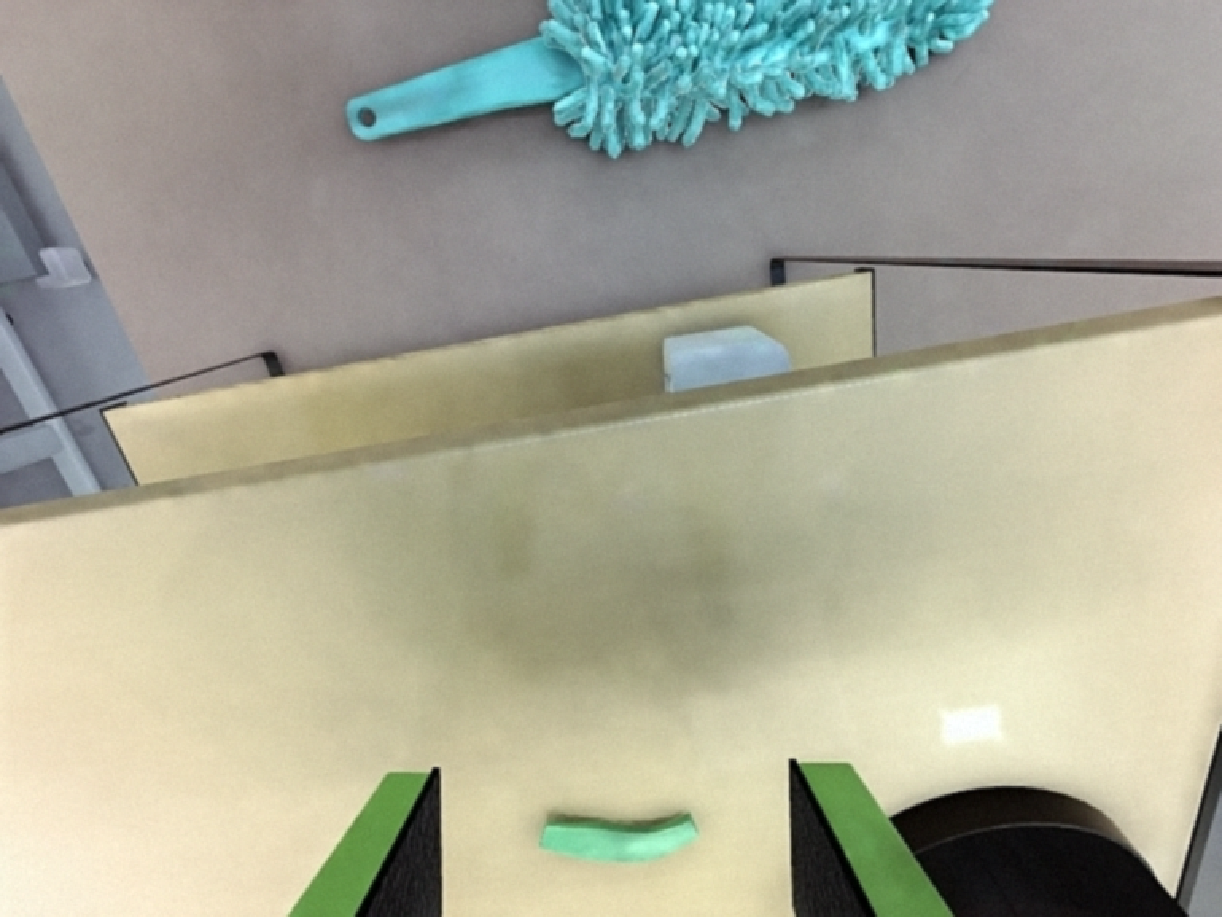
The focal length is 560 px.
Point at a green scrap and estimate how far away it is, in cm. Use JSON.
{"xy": [581, 842], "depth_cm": 13.4}
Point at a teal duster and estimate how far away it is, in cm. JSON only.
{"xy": [669, 53], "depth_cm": 32.4}
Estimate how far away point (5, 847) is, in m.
0.138
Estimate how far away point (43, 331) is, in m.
1.265
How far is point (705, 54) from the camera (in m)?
0.336
